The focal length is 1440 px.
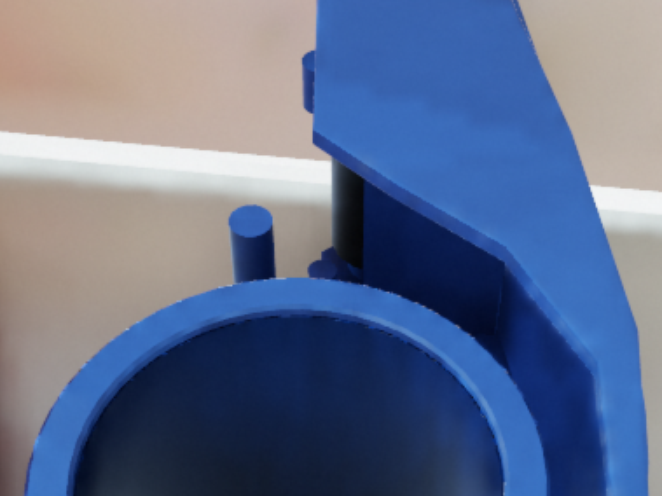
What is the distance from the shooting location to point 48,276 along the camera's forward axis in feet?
1.027

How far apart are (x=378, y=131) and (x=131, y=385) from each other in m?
0.057

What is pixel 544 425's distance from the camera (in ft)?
0.867

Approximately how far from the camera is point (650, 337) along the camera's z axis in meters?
0.300

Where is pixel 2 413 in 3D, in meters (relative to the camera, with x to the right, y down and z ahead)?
(-0.064, 0.033, 0.289)

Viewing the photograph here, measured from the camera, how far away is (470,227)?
22.1 centimetres

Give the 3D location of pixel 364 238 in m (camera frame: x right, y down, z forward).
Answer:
(0.007, -0.002, 0.281)

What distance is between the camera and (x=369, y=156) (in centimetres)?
23.1

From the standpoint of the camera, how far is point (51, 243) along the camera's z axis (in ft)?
1.048

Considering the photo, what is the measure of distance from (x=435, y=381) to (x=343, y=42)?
0.064m

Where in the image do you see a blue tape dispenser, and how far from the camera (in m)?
[311, 399], 0.242 m

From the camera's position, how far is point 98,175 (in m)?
0.333

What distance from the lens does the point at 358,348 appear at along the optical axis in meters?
0.229
